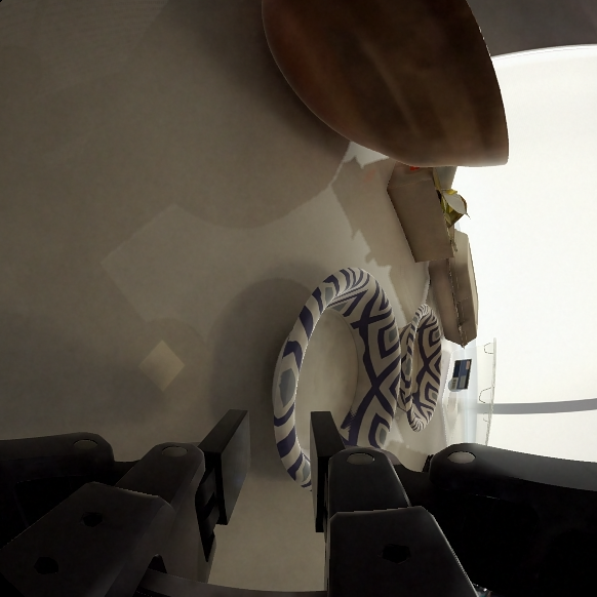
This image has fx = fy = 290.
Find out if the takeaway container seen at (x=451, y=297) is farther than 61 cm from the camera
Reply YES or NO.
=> NO
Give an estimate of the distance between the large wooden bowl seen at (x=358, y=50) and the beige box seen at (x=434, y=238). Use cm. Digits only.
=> 29.3
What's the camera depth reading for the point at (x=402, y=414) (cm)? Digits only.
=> 33.7
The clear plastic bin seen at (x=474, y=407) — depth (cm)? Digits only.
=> 47.7
